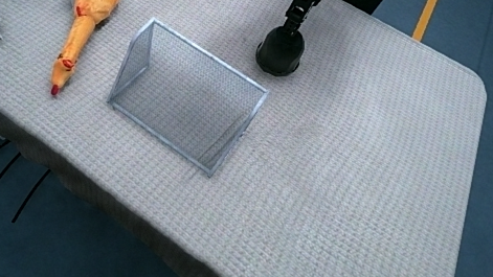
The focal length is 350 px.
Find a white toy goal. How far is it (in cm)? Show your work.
Pixel: (165, 74)
Edges: (123, 60), (241, 135)
Size in pixels = √((241 - 123)² + (135 - 60)²) = 140 px
Actual size ≈ 19.8 cm
Depth = focal length × actual size / size in pixels = 350 × 19.8 / 140 = 49.5 cm
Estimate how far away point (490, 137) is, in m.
1.577
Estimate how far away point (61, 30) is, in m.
0.608
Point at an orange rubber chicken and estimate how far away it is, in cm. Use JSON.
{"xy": [95, 2], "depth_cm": 58.3}
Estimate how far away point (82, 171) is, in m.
0.490
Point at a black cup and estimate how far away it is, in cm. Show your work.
Pixel: (285, 60)
Edges: (264, 38), (300, 59)
Size in pixels = √((300 - 264)² + (59 - 38)²) = 42 px
Actual size ≈ 7.1 cm
Depth = focal length × actual size / size in pixels = 350 × 7.1 / 42 = 59.2 cm
